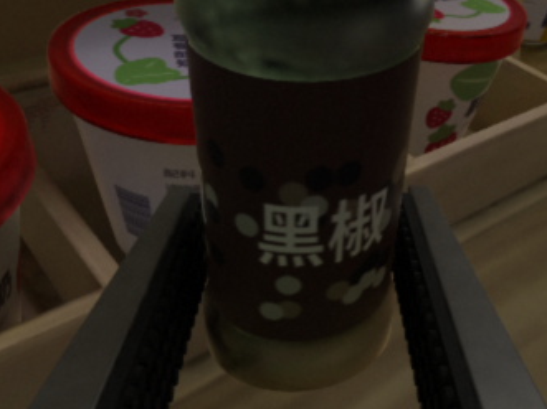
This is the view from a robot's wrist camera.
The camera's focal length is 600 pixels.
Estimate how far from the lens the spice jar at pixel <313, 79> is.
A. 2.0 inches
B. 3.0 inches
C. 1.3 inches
B.
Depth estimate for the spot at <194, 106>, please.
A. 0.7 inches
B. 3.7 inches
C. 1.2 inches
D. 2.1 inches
B.
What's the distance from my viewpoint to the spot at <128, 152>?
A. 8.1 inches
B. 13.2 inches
A.
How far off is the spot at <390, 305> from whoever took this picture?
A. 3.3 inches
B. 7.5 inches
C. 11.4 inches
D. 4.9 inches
D.
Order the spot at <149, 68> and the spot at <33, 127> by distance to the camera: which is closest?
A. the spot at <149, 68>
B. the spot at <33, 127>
A.
